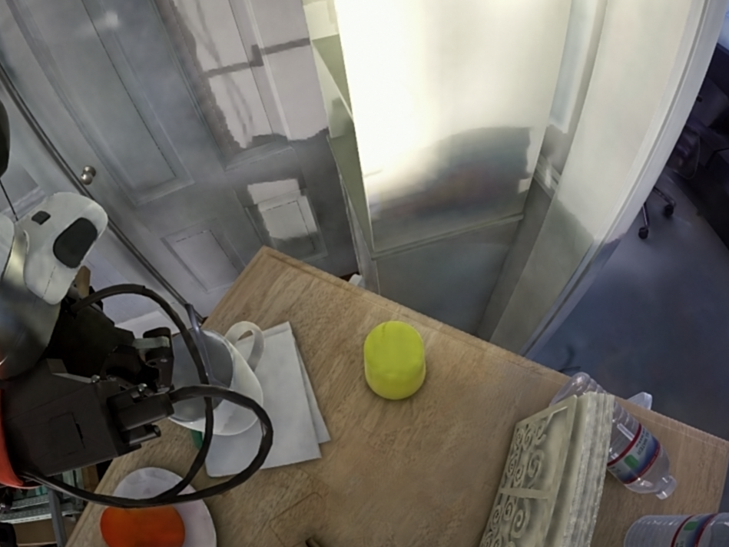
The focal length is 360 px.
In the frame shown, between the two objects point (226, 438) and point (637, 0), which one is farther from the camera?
point (226, 438)

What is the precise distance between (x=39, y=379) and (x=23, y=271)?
59mm

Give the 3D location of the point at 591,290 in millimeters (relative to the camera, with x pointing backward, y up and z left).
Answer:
(-1394, -78, -1027)

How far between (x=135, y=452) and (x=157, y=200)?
833 mm

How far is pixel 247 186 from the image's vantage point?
1054 mm

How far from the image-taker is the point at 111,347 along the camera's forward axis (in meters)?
0.20

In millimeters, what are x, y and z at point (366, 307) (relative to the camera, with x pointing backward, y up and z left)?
(-468, -45, -2)

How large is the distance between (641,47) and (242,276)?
1.980 ft

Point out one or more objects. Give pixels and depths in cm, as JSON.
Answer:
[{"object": "yellow cup", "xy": [389, 342], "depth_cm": 35.5}]

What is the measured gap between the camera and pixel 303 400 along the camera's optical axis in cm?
40.2

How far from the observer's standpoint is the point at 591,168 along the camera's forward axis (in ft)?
1.35

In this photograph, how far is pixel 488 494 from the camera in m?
0.33

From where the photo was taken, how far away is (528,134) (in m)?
0.47

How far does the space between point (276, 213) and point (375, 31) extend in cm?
93.5

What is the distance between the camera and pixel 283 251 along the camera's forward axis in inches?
53.09

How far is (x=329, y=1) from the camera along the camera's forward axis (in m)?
0.53

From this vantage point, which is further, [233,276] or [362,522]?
[233,276]

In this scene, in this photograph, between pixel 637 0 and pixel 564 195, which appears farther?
pixel 564 195
